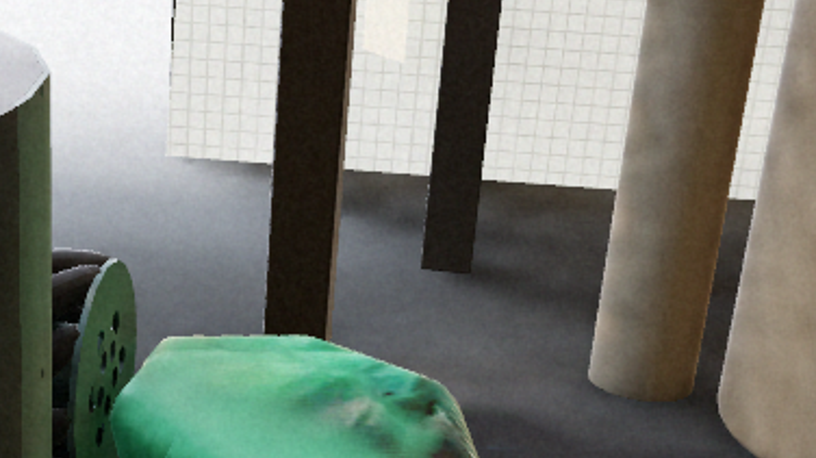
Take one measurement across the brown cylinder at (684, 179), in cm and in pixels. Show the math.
Physical span ≈ 7.5 cm
Endpoints: (620, 168), (730, 188)
Span in the image = √((730 - 620)² + (188 - 168)²) = 112 px
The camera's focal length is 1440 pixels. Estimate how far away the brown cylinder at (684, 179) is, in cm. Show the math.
Depth = focal length · physical span / span in the image = 1440 · 7.5 / 112 = 96.4 cm
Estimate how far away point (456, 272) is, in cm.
128.1
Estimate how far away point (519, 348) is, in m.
1.117
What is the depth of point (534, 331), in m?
1.156
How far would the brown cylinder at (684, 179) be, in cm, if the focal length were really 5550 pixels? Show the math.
Depth = focal length · physical span / span in the image = 5550 · 7.5 / 112 = 371.7 cm
